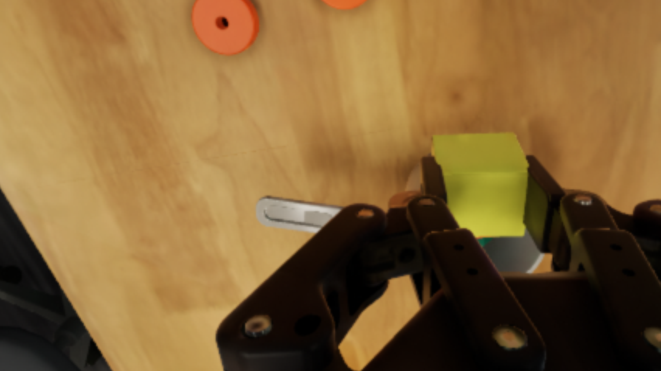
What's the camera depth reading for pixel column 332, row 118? 27.4 cm
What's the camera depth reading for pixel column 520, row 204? 14.8 cm
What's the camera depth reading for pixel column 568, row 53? 23.5 cm
